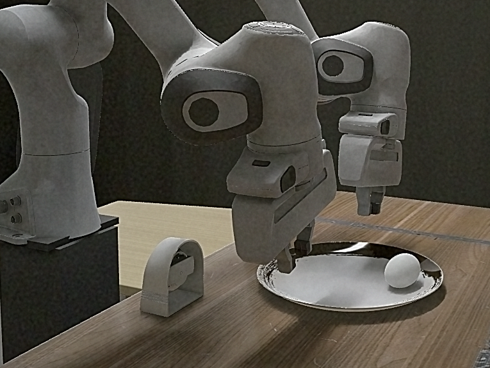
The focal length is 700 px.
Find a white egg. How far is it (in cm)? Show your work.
Pixel: (401, 265)
Edge pixels: (384, 270), (420, 270)
Size in the image = 420 - 384 = 36 px
True size ≈ 4.9 cm
Depth = focal length · true size / size in the image = 700 · 4.9 / 36 = 95.3 cm
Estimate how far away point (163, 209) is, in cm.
230.5
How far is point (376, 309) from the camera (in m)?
0.868
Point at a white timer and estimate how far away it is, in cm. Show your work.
Pixel: (174, 289)
Edge pixels: (169, 315), (179, 237)
Size in the image = √((179 - 169)² + (315 - 237)²) = 79 px
True size ≈ 9.6 cm
Depth = focal length · true size / size in the image = 700 · 9.6 / 79 = 85.1 cm
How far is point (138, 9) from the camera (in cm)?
83.0
